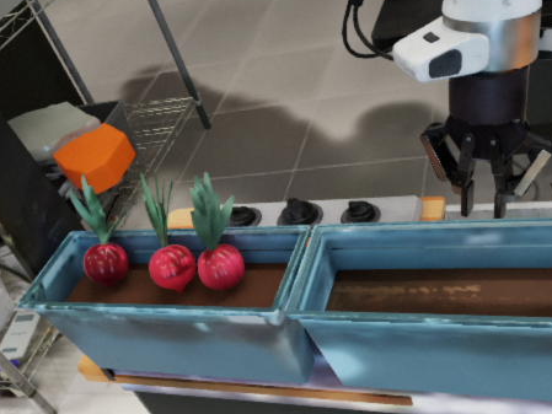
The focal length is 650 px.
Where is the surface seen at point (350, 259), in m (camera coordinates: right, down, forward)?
(0.065, 0.046, 0.552)

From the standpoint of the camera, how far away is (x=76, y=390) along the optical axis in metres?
1.528

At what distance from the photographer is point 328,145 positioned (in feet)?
6.583

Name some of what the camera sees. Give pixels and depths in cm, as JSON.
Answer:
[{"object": "blue planter", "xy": [382, 291], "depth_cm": 52.7}, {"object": "radish", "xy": [167, 270], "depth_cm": 57.0}]

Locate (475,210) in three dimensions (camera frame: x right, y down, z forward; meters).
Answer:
(0.240, 0.005, 0.771)

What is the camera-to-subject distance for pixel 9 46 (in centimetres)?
217.4

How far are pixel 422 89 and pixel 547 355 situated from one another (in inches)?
68.72

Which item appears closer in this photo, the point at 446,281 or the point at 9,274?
the point at 446,281

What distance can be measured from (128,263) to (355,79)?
5.761 feet

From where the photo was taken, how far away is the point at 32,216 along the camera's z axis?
0.627 metres

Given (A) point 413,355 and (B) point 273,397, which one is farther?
(B) point 273,397

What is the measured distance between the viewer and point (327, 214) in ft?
2.648

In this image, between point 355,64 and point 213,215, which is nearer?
point 213,215

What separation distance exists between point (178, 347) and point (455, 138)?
0.352 metres

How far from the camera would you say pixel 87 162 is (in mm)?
1563

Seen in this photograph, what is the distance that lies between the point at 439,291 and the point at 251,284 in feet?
0.538

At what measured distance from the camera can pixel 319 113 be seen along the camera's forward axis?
85.50 inches

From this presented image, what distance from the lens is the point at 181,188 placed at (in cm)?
207.3
